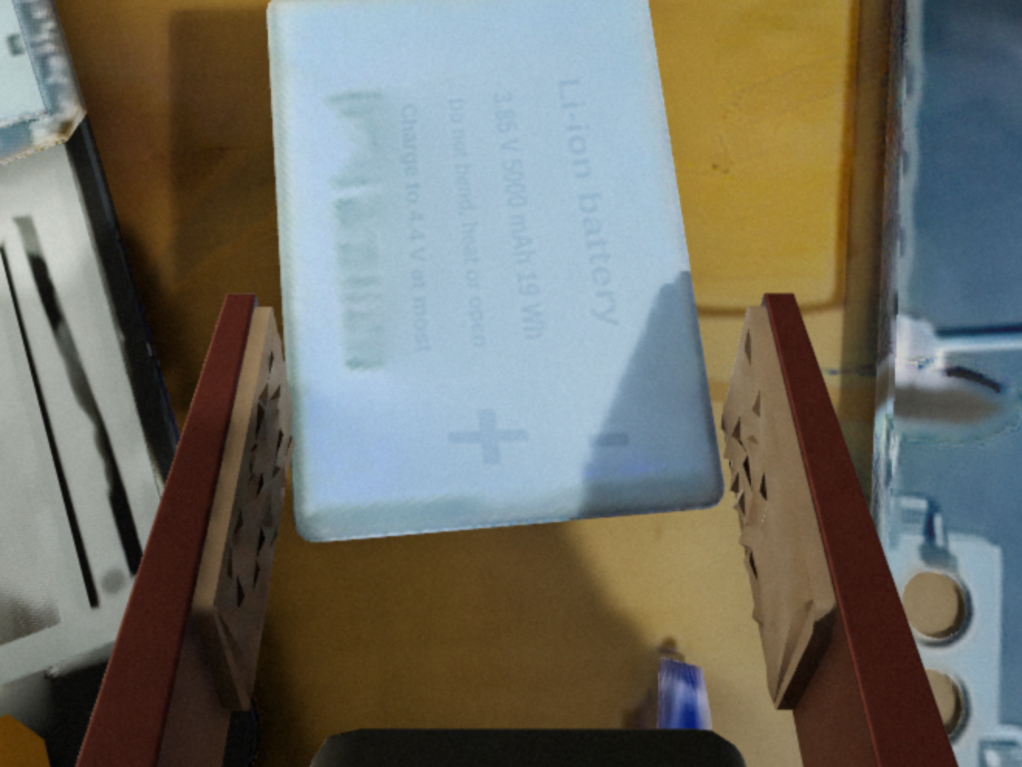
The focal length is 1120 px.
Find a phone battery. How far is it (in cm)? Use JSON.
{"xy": [561, 245], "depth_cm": 14.8}
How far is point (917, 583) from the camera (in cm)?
18.6
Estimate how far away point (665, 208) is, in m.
0.149
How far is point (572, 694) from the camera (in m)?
0.180
